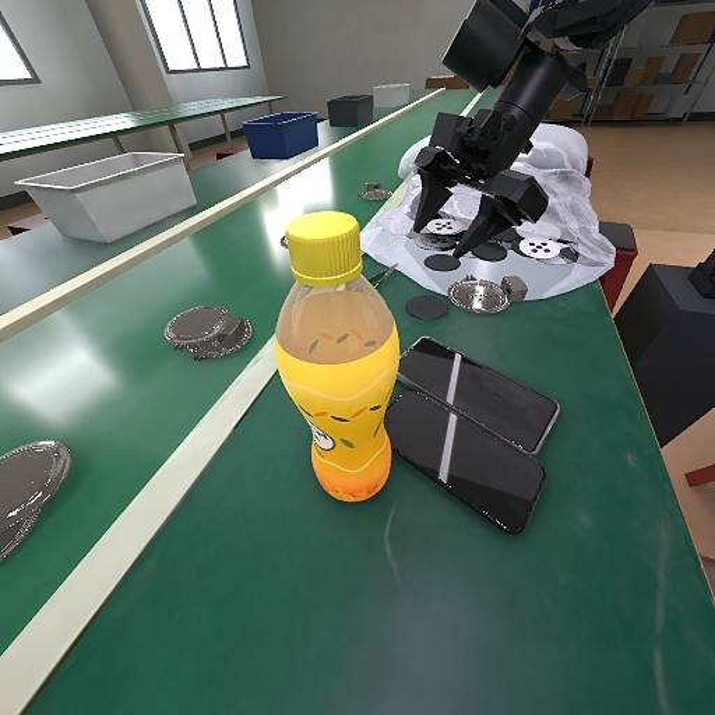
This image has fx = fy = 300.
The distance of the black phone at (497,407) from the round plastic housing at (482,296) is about twenty-one centimetres.
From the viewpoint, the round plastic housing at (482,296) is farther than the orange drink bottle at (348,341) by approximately thirty-two centimetres.
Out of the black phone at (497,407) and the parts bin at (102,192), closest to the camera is the black phone.
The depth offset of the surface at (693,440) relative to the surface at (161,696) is eighty-eight centimetres.
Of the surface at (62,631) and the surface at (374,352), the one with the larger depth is the surface at (62,631).
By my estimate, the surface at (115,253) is sixty-five centimetres from the camera.
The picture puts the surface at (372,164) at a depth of one hundred fifteen centimetres.
